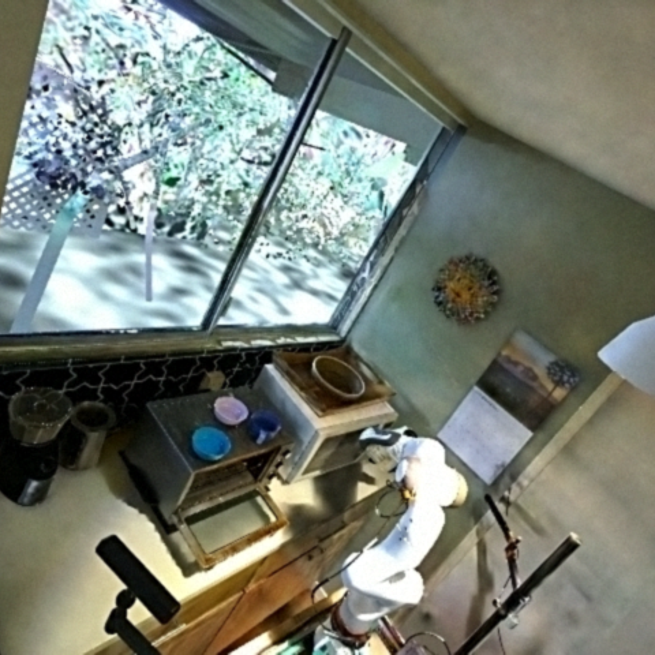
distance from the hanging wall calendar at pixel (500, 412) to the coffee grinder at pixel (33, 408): 5 feet
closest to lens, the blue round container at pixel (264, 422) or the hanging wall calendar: the blue round container
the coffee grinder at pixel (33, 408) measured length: 1 foot
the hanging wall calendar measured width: 1 foot
